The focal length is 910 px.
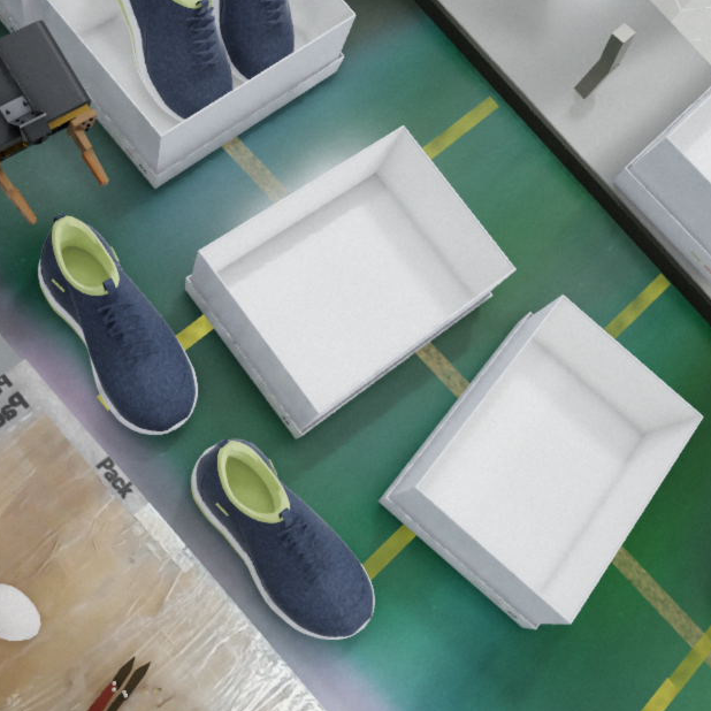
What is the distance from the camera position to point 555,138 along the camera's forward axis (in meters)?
1.28

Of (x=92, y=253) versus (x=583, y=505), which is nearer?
(x=92, y=253)

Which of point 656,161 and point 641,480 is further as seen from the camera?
point 656,161

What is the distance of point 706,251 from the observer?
48.89 inches

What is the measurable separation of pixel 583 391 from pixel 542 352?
74 millimetres

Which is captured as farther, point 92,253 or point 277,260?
point 277,260

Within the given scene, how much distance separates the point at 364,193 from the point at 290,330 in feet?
0.71

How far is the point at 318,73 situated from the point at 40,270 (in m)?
0.45

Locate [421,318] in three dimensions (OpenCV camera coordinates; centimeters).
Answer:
(8.4, -4.8, 117.1)

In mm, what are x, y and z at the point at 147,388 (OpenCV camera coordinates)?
(-227, 36, 993)

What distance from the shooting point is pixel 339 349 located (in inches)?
44.50

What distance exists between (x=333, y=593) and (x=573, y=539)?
1.097ft

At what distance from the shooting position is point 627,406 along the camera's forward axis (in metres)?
1.19

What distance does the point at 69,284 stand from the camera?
0.98m

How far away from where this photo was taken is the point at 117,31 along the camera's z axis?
116.8 centimetres

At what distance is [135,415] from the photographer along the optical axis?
39.28 inches

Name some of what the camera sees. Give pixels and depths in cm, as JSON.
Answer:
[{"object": "navy shoe", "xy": [247, 492], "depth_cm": 101.7}]

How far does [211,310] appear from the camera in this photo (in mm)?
1066
